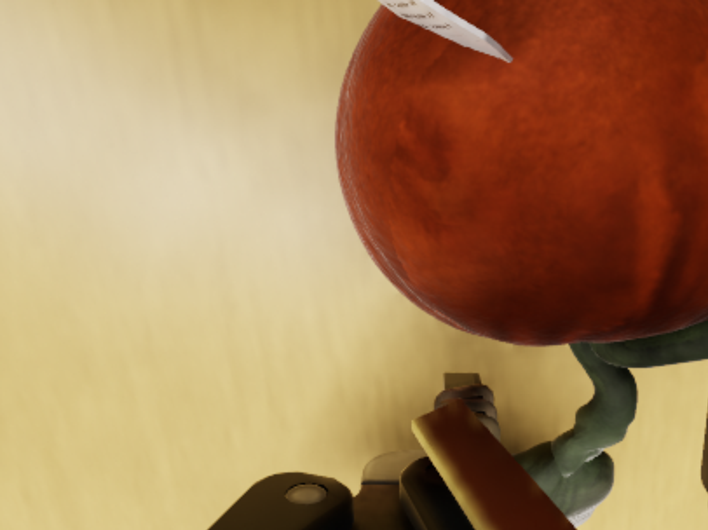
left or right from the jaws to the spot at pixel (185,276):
left
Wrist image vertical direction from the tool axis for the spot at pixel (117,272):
up
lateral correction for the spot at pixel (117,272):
left: 4 inches
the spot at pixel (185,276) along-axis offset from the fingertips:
2 inches
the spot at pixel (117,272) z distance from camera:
8 inches
